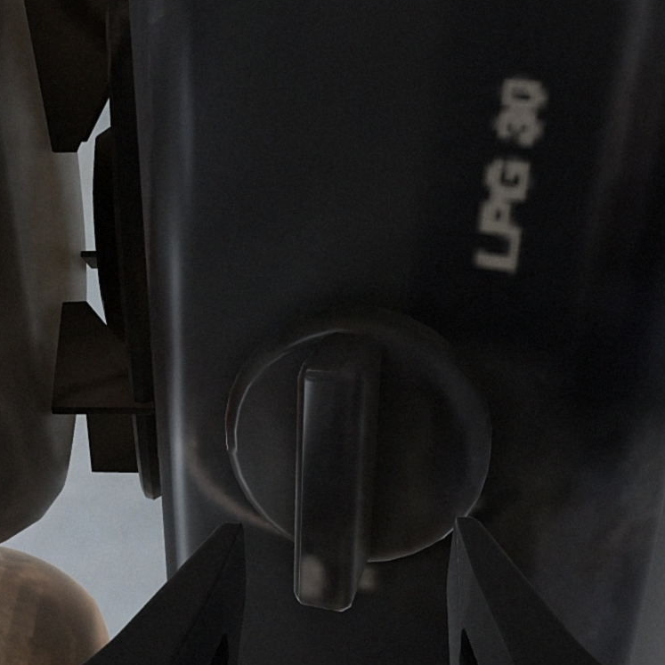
<question>More than 72 mm between the camera and the spot at (166, 291)? Yes or no?</question>
<answer>Yes</answer>
<question>the depth at the spot at (262, 54)? Report lengths in mm.</question>
<answer>133</answer>
<question>From where this photo was taken, how far away is the spot at (585, 571)? Report lengths in mm.</question>
<answer>140</answer>
<question>Depth comparison between the spot at (234, 549) and the spot at (274, 150): which is farther?</question>
<answer>spot at (274, 150)</answer>
